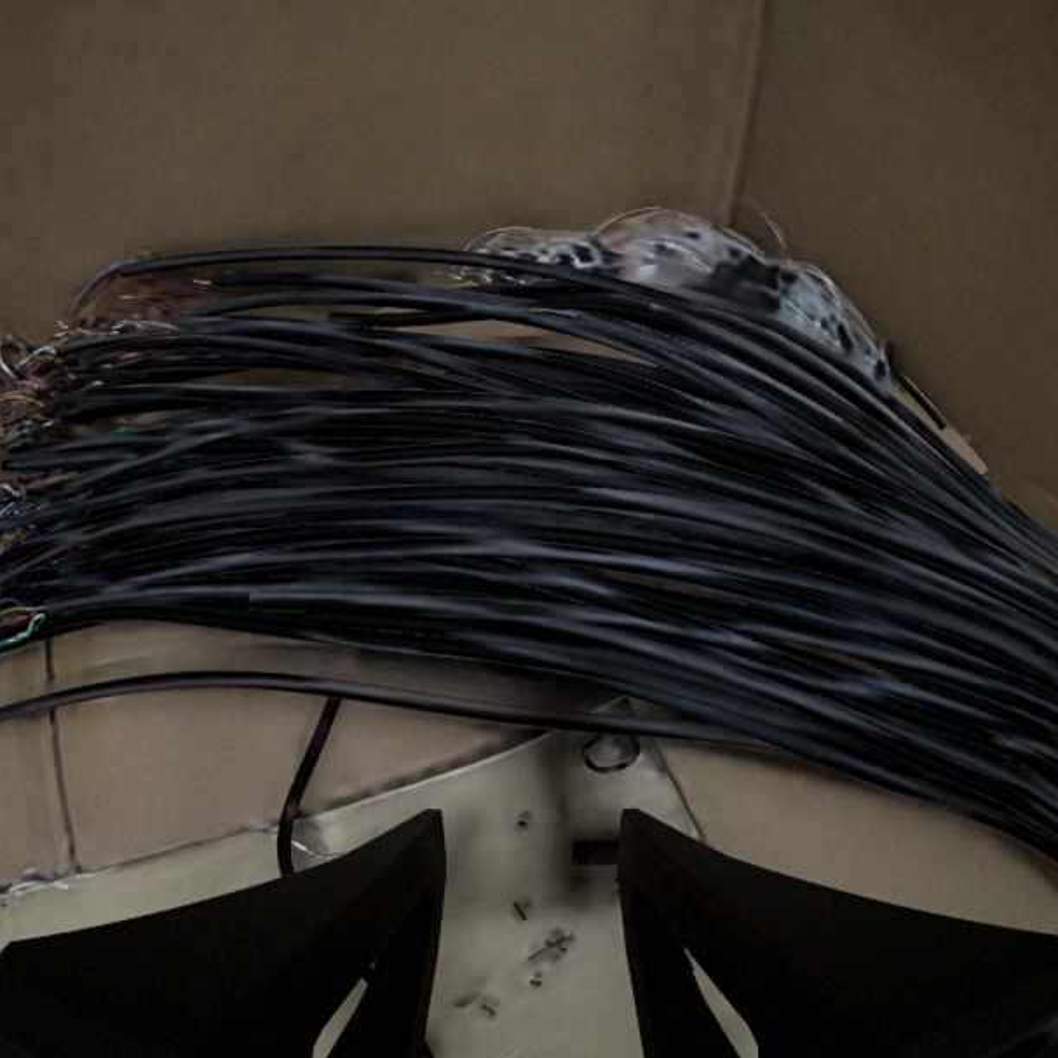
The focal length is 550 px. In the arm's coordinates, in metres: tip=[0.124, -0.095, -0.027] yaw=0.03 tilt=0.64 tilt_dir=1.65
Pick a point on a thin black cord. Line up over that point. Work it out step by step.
Thin black cord: pixel (309, 767)
Going straight down, the gripper lands at: (536, 838)
Error right in the picture: about -0.057 m
Error up in the picture: about 0.015 m
Picture right, in the arm's axes = (cos(yaw), sin(yaw)) = (cos(0.03), sin(0.03)) = (1.000, 0.030)
Picture up, in the arm's axes = (-sin(yaw), cos(yaw)) = (-0.030, 1.000)
Move = error right * picture right + error up * picture up = -0.057 * (1.000, 0.030) + 0.015 * (-0.030, 1.000) = (-0.057, 0.013) m
Goal = tip + move = (0.124, -0.095) + (-0.057, 0.013) = (0.067, -0.082) m
Distance to move = sqrt((-0.057)^2 + 0.013^2) = 0.058 m
Lined up already (within 0.02 m)? 0.058 >= 0.02, so no
